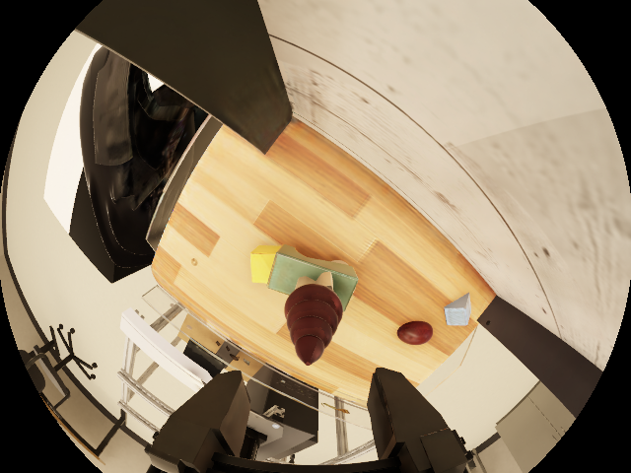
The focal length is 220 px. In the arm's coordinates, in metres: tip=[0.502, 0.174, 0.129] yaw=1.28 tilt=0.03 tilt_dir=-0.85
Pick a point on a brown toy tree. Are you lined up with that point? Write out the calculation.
Brown toy tree: pixel (311, 332)
Going straight down, the gripper lands at: (311, 344)
Error right in the picture: about 0.000 m
Error up in the picture: about 0.017 m
Picture right, in the arm's axes = (cos(yaw), sin(yaw)) = (cos(1.28), sin(1.28)) = (0.287, 0.958)
Picture up, in the arm's axes = (-sin(yaw), cos(yaw)) = (-0.958, 0.287)
Move = error right * picture right + error up * picture up = 0.000 * (0.287, 0.958) + 0.017 * (-0.958, 0.287) = (-0.016, 0.005) m
Goal = tip + move = (0.502, 0.174) + (-0.016, 0.005) = (0.486, 0.179) m
Distance to move = sqrt((-0.016)^2 + 0.005^2) = 0.017 m
Lined up (within 0.02 m)? 0.017 < 0.02, so yes
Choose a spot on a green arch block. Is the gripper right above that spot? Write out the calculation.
Green arch block: pixel (293, 265)
Going straight down, the gripper lands at: (311, 344)
Error right in the picture: about -0.015 m
Error up in the picture: about 0.028 m
Picture right, in the arm's axes = (cos(yaw), sin(yaw)) = (cos(1.28), sin(1.28)) = (0.287, 0.958)
Picture up, in the arm's axes = (-sin(yaw), cos(yaw)) = (-0.958, 0.287)
Move = error right * picture right + error up * picture up = -0.015 * (0.287, 0.958) + 0.028 * (-0.958, 0.287) = (-0.031, -0.006) m
Goal = tip + move = (0.502, 0.174) + (-0.031, -0.006) = (0.471, 0.168) m
Distance to move = sqrt((-0.031)^2 + (-0.006)^2) = 0.032 m
Lined up (within 0.02 m)? 0.032 >= 0.02, so no
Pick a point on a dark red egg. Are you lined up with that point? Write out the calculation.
Dark red egg: pixel (411, 336)
Going straight down, the gripper lands at: (311, 344)
Error right in the picture: about 0.107 m
Error up in the picture: about -0.072 m, ignoring height (the point only appears above the landing spot because of the viewpoint)
Picture right, in the arm's axes = (cos(yaw), sin(yaw)) = (cos(1.28), sin(1.28)) = (0.287, 0.958)
Picture up, in the arm's axes = (-sin(yaw), cos(yaw)) = (-0.958, 0.287)
Move = error right * picture right + error up * picture up = 0.107 * (0.287, 0.958) + (-0.072) * (-0.958, 0.287) = (0.100, 0.082) m
Goal = tip + move = (0.502, 0.174) + (0.100, 0.082) = (0.602, 0.256) m
Distance to move = sqrt(0.100^2 + 0.082^2) = 0.129 m
Lined up (within 0.02 m)? 0.129 >= 0.02, so no
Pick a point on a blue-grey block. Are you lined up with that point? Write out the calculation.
Blue-grey block: pixel (452, 314)
Going straight down, the gripper lands at: (311, 344)
Error right in the picture: about 0.161 m
Error up in the picture: about -0.054 m, ignoring height (the point only appears above the landing spot because of the viewpoint)
Picture right, in the arm's axes = (cos(yaw), sin(yaw)) = (cos(1.28), sin(1.28)) = (0.287, 0.958)
Picture up, in the arm's axes = (-sin(yaw), cos(yaw)) = (-0.958, 0.287)
Move = error right * picture right + error up * picture up = 0.161 * (0.287, 0.958) + (-0.054) * (-0.958, 0.287) = (0.098, 0.139) m
Goal = tip + move = (0.502, 0.174) + (0.098, 0.139) = (0.600, 0.313) m
Distance to move = sqrt(0.098^2 + 0.139^2) = 0.170 m
Lined up (within 0.02 m)? 0.170 >= 0.02, so no
